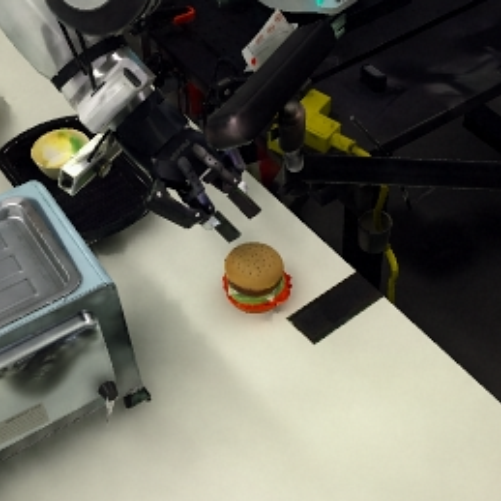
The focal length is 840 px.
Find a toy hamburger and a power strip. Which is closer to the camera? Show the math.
Toy hamburger: pixel (248, 287), depth ≈ 96.6 cm
Power strip: pixel (322, 134), depth ≈ 110.1 cm
Depths: 96.6 < 110.1
Answer: toy hamburger
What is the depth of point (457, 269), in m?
2.026
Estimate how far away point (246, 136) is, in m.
0.676
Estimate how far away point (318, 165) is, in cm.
79.2
